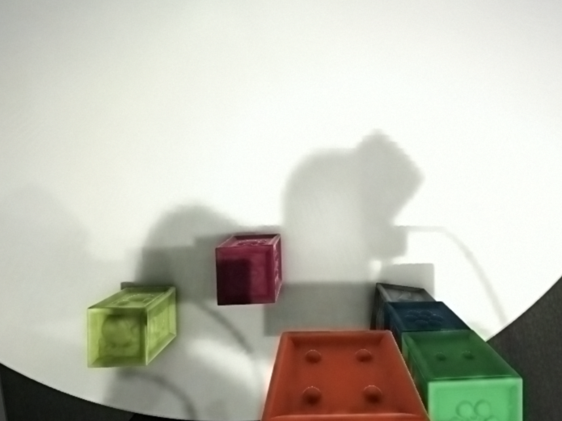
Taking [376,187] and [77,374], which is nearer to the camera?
[376,187]

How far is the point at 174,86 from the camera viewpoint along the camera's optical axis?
1.083ft

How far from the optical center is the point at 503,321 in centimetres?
29.9

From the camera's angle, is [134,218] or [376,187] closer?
[376,187]

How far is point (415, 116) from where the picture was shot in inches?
11.53

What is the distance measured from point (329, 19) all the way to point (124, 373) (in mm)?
447

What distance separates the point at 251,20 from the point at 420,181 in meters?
0.25

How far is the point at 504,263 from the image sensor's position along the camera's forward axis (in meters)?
0.29

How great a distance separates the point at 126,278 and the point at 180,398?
14.5 centimetres

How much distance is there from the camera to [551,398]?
99.3cm

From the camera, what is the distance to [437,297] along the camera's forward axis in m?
0.31

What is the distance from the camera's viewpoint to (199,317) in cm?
35.0

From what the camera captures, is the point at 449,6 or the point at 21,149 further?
the point at 21,149

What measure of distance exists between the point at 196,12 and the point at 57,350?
0.40m

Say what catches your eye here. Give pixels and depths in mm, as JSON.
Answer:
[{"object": "magenta cube", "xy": [248, 279], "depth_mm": 284}, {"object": "blue cube", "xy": [445, 317], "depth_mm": 231}, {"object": "yellow-green cube", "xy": [111, 339], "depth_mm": 307}]

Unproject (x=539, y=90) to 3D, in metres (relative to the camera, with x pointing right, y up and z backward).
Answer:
(0.285, 0.132, -0.269)

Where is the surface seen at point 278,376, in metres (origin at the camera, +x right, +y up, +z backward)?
(0.001, -0.063, -0.120)

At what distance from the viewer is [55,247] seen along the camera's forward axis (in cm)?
36.6
